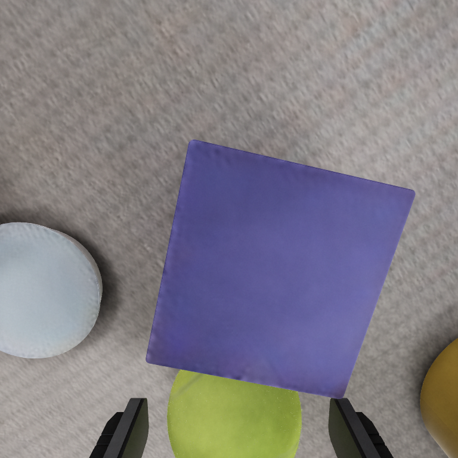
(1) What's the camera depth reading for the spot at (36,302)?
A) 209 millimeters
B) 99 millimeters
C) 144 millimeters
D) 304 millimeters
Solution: C
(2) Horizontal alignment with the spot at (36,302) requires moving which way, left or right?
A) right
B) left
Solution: B
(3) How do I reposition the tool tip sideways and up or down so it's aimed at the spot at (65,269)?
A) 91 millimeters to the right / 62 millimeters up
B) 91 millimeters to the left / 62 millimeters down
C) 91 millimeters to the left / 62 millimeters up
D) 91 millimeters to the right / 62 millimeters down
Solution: C
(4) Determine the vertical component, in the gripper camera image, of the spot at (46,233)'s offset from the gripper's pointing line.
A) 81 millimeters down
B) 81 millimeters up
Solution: B
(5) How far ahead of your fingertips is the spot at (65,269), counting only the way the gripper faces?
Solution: 20 millimeters
